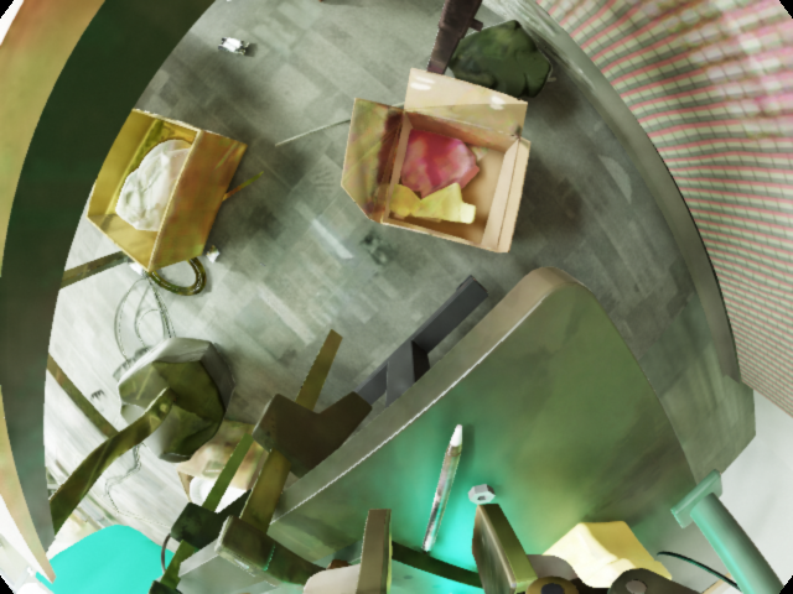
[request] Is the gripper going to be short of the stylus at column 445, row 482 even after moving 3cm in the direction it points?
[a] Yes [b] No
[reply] a
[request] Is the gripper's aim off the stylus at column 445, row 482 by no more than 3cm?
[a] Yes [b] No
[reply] a
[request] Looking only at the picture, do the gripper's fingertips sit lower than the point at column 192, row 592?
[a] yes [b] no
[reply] b
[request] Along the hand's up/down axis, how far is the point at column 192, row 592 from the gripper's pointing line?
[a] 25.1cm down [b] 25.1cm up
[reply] a
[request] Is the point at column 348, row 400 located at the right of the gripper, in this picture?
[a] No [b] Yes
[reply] a
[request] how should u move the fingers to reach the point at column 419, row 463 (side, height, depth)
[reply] 0.2cm to the left / 0.1cm up / 4.7cm forward
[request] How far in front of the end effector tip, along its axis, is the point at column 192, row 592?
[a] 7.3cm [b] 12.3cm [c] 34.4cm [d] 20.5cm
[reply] b
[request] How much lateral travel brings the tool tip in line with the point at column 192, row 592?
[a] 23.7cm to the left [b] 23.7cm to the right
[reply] a
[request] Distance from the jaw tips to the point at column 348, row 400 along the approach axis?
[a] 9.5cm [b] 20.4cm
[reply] b
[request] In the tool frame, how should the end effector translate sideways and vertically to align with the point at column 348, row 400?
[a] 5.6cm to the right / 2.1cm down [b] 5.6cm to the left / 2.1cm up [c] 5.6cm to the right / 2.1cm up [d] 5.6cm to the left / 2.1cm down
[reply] d
